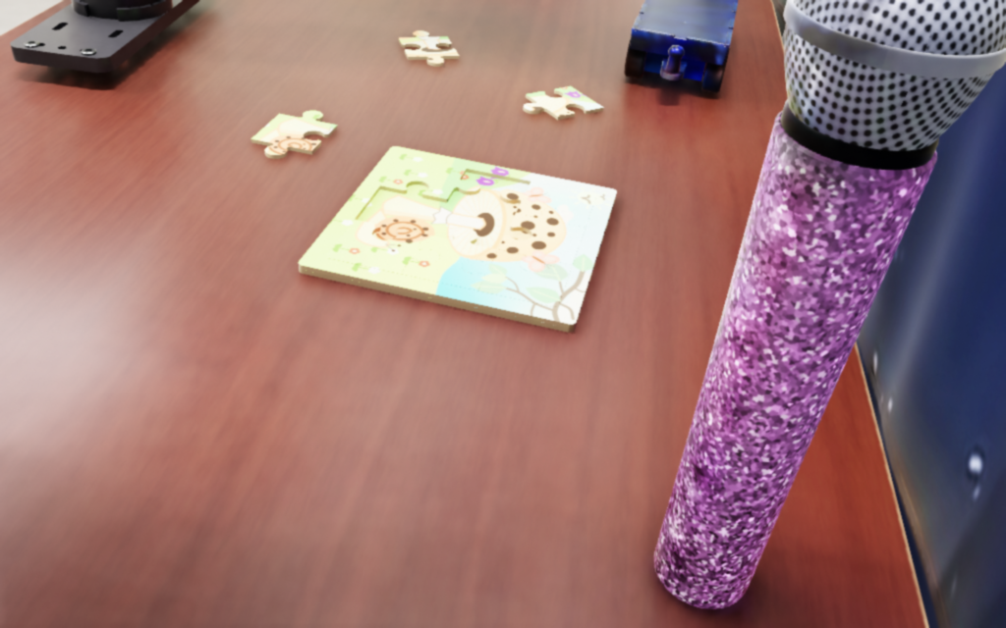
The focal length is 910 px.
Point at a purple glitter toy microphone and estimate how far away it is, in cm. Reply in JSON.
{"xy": [808, 206], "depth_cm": 22.6}
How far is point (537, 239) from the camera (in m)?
0.502
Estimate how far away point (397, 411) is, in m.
0.391
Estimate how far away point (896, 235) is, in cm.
23.1
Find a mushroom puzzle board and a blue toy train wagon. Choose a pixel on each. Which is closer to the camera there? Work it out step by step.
Mushroom puzzle board: at (486, 215), depth ≈ 52.3 cm
Blue toy train wagon: at (655, 45), depth ≈ 68.0 cm
Comparison: 52.3 < 68.0
Closer: mushroom puzzle board
